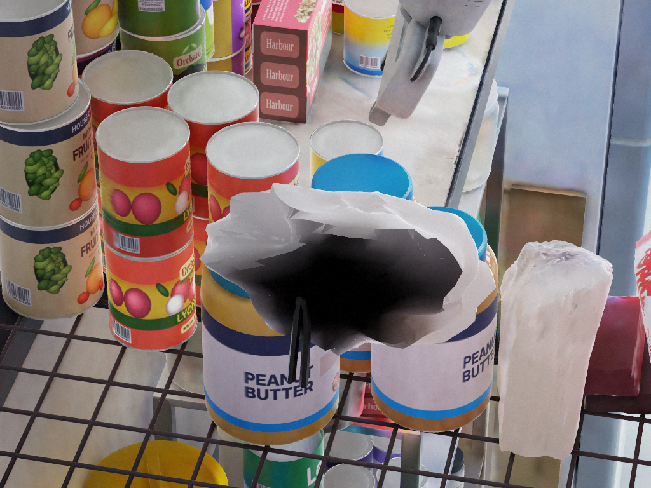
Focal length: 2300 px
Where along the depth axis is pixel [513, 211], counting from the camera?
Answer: 367 cm
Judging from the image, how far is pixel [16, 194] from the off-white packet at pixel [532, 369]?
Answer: 51 cm
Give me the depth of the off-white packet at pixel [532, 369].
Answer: 200 cm
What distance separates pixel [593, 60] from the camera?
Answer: 348 cm
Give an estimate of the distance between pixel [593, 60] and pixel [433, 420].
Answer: 150 cm
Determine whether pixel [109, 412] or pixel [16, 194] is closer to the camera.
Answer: pixel [16, 194]
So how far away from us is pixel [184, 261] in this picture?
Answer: 214 cm
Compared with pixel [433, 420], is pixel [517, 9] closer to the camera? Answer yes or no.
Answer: no
